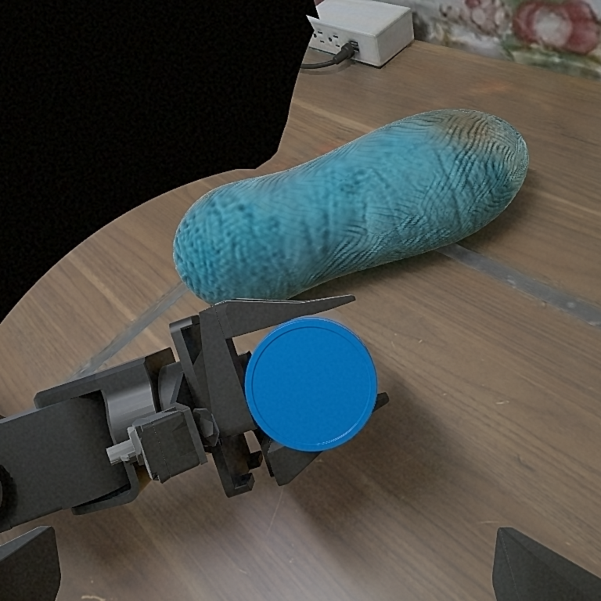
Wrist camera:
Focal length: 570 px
Prompt: What's the planar correction from the current tool axis to the blue yarn at pixel (429, 203) in centimetres? Return JSON. Use signs: + is right and up.
Response: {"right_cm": 10.9, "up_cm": 3.1}

Prompt: Figure out whether the spot at (530, 249) lies left or right of the hand. Return JSON.
Response: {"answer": "right"}

Prompt: Need the left-right offset of the spot at (402, 320) wrt the fingertips. (Unit: centimetres) Return JSON. Count right as positive.
Response: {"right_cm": 9.4}

Prompt: What's the remaining forward stroke to the blue yarn at pixel (429, 203) in centimetres? Return JSON.
Response: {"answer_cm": 36.3}

Prompt: Before approaching the spot at (296, 217), how far must I move horizontally and vertically to be lined up in centimetres? Return JSON. Positive means right and up.
Response: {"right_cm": 0.2, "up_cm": 1.9}

